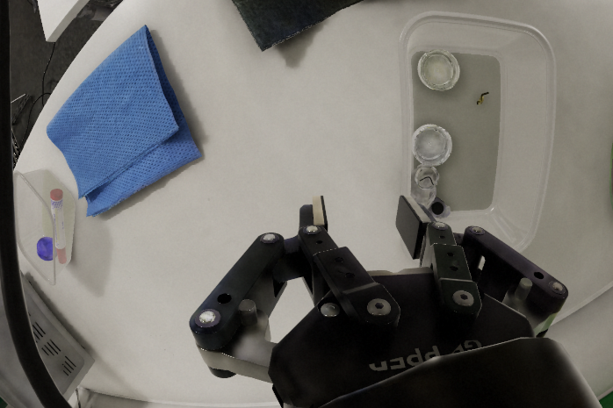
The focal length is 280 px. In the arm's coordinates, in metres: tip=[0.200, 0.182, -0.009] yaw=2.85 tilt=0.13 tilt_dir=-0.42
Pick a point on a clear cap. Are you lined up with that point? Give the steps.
Clear cap: at (430, 67)
Going straight down, the gripper lands at: (357, 174)
Gap right in the picture ~ 0.055 m
Gap up in the picture ~ 0.089 m
Picture right, in the arm's axes = (cos(yaw), sin(yaw)) = (cos(2.85), sin(2.85)) = (-0.958, 0.287)
Picture up, in the arm's axes = (-sin(yaw), cos(yaw)) = (-0.287, -0.958)
Move = gap right * picture right + gap up * picture up = 0.055 * (-0.958, 0.287) + 0.089 * (-0.287, -0.958) = (-0.078, -0.069) m
New position = tip + move = (0.200, 0.182) + (-0.078, -0.069) = (0.122, 0.113) m
Distance to move = sqrt((-0.078)**2 + (-0.069)**2) = 0.104 m
Lined up (within 0.02 m)? 0.104 >= 0.02, so no
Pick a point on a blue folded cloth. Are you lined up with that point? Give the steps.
Blue folded cloth: at (135, 98)
Going straight down, the gripper lands at: (357, 174)
Gap right in the picture ~ -0.195 m
Gap up in the picture ~ 0.076 m
Picture right, in the arm's axes = (cos(yaw), sin(yaw)) = (cos(2.85), sin(2.85)) = (-0.958, 0.287)
Picture up, in the arm's axes = (-sin(yaw), cos(yaw)) = (-0.287, -0.958)
Move = gap right * picture right + gap up * picture up = -0.195 * (-0.958, 0.287) + 0.076 * (-0.287, -0.958) = (0.165, -0.129) m
New position = tip + move = (0.200, 0.182) + (0.165, -0.129) = (0.365, 0.053) m
Distance to move = sqrt(0.165**2 + (-0.129)**2) = 0.209 m
Lined up (within 0.02 m)? 0.209 >= 0.02, so no
